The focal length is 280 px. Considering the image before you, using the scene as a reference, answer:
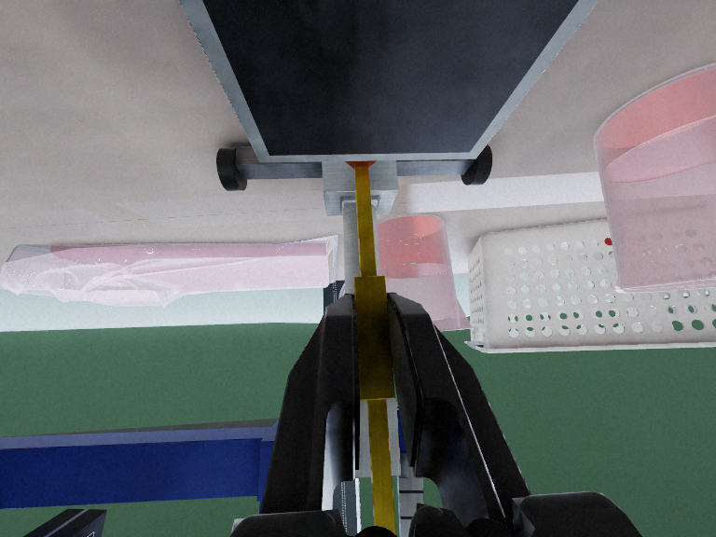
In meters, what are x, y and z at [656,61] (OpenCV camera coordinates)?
(0.132, -0.092, 0.124)

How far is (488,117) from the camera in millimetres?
76

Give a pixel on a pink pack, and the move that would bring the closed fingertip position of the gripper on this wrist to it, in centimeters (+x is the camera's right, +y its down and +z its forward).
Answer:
(271,265), offset (-12.3, -1.6, 28.3)

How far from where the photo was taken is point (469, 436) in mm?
46

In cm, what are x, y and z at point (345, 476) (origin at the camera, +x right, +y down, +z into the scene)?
(-0.3, 4.8, 6.4)

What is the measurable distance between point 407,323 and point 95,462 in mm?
119

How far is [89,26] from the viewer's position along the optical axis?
0.10 metres

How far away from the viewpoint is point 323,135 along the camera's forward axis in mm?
80

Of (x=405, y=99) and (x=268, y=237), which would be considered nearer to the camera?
(x=405, y=99)

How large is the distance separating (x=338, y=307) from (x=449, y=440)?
0.141 ft

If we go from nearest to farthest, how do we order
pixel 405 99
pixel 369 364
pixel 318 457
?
pixel 318 457
pixel 405 99
pixel 369 364

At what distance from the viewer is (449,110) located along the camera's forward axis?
0.238 feet

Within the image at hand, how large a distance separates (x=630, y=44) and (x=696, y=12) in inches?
0.71

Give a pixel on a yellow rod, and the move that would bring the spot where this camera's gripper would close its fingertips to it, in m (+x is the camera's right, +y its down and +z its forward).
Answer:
[368, 291], offset (0.000, -0.004, -0.007)

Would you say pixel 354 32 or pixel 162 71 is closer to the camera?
pixel 354 32

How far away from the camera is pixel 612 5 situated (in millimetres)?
101

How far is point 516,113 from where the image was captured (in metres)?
0.15

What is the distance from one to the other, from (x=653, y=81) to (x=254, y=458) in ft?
0.79

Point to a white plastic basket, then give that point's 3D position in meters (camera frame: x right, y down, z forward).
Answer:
[566, 254], at (0.237, -0.016, 0.320)

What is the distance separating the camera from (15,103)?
0.13m
